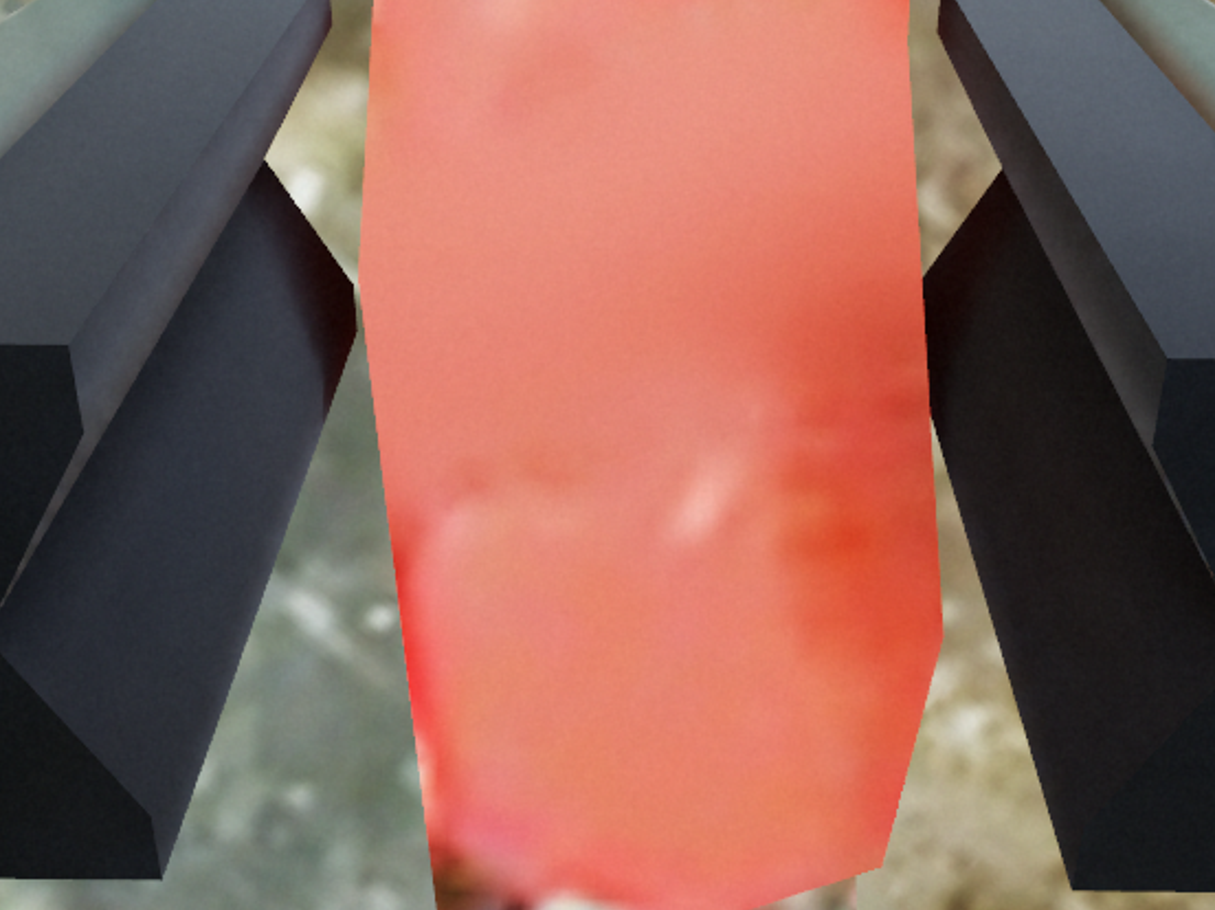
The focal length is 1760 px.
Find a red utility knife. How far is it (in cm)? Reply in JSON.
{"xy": [596, 825], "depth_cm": 9.4}
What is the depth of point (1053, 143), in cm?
7.1
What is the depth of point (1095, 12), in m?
0.089
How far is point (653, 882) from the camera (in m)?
0.094
